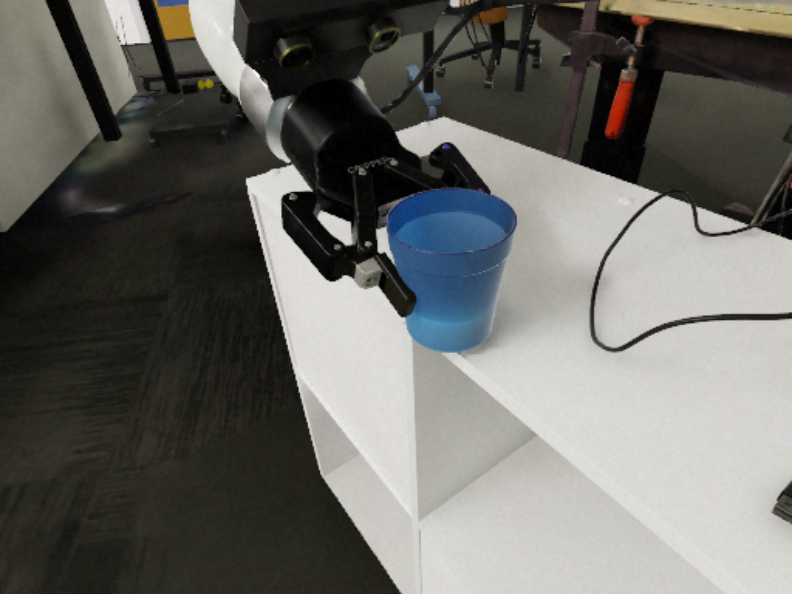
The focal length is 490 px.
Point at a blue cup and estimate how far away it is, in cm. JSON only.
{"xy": [466, 260], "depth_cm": 25.7}
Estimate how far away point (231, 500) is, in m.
0.91
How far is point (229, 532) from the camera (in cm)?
86.4
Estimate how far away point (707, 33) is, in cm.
58.9
